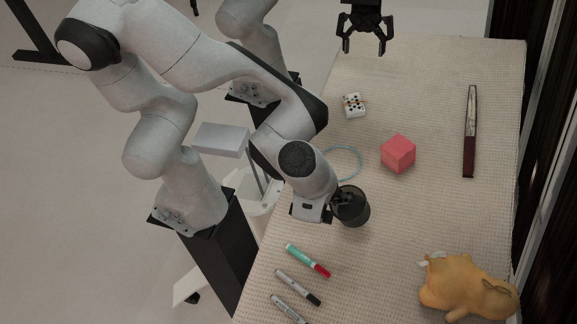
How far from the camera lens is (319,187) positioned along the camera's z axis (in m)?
1.02

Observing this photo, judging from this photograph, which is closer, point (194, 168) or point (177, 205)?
point (194, 168)

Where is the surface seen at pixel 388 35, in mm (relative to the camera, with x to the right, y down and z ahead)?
(253, -321, 1334)

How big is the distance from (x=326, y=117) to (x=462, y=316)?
0.52m

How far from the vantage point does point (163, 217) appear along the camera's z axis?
148.3 centimetres

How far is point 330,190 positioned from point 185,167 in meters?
0.38

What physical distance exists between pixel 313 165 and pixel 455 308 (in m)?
0.47

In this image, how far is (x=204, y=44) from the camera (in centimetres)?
93.2

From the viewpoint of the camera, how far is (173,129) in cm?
119.1

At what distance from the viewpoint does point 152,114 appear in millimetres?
1193

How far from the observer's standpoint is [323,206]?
1073 mm

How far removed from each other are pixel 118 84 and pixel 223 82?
0.794 feet

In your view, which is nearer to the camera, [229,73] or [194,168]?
[229,73]

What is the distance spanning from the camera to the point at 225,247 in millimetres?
1503

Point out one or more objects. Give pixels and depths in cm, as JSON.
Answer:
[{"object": "red capped pen", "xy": [307, 261], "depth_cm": 131.1}, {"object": "black capped pen", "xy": [293, 285], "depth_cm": 127.7}, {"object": "pink cube block", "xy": [403, 153], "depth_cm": 140.4}, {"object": "folded fan", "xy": [467, 142], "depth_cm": 145.9}, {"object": "yellow plush toy", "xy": [453, 285], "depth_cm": 112.1}, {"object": "blue capped pen", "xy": [293, 316], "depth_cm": 122.8}]

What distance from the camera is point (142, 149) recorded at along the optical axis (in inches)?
44.91

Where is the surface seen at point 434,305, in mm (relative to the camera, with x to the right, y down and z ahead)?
(320, 315, 1159)

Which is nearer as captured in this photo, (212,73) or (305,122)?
(212,73)
